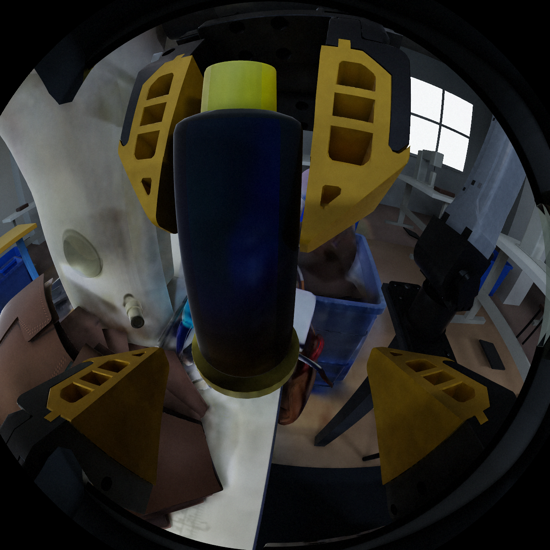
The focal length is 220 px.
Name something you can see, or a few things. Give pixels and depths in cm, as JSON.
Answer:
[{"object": "dark blue tool handle", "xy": [182, 336], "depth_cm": 24.3}, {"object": "black thread cone", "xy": [235, 158], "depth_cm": 4.2}]

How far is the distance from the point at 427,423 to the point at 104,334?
0.271m

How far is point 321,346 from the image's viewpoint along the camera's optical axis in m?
0.301

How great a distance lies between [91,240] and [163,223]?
131 millimetres

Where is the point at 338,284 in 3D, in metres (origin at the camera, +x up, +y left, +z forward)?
(-0.032, -0.219, 0.733)

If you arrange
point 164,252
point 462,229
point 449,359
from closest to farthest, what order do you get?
point 449,359 → point 462,229 → point 164,252

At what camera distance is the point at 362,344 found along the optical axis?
70.9 centimetres

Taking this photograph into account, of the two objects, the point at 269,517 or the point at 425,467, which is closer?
the point at 425,467

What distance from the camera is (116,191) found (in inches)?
4.93

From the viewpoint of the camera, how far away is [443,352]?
0.215 m

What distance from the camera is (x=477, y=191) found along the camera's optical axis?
14.0 centimetres

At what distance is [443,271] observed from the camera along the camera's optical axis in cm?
17.3

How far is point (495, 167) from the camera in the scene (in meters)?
0.116

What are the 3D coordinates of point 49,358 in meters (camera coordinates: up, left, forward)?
(-0.059, 0.161, 0.087)

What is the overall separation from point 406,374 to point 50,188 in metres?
0.242

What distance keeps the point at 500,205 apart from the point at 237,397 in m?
0.278

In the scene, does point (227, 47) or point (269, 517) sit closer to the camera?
point (227, 47)

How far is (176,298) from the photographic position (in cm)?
30.4
